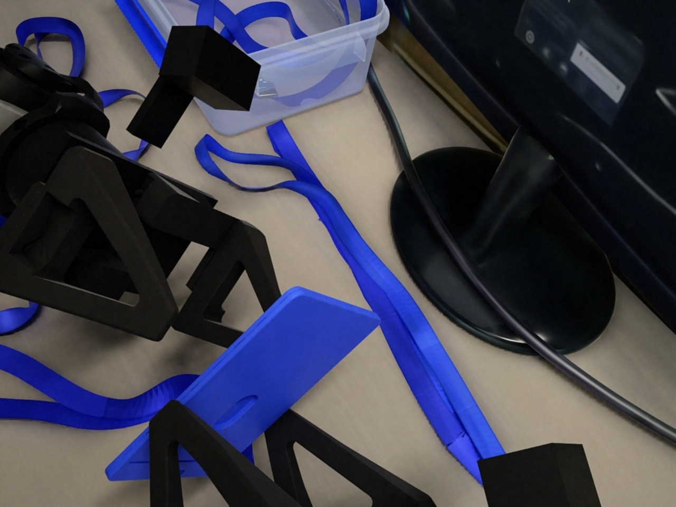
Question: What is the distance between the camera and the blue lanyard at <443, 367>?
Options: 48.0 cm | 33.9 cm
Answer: 48.0 cm

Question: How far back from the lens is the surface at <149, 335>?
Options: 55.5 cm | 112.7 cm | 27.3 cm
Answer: 27.3 cm

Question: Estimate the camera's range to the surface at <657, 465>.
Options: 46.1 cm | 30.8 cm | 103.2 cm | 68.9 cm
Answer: 46.1 cm

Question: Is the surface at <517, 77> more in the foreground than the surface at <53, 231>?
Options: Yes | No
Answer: No

